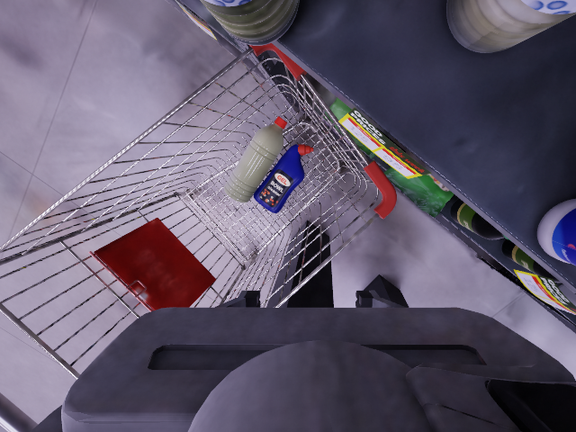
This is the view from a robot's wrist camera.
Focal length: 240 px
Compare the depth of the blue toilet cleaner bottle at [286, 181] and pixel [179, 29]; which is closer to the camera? The blue toilet cleaner bottle at [286, 181].
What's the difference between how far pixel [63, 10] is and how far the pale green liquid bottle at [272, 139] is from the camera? 487 mm.
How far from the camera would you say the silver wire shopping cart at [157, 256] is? 634 mm.
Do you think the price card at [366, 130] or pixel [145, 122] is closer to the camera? The price card at [366, 130].
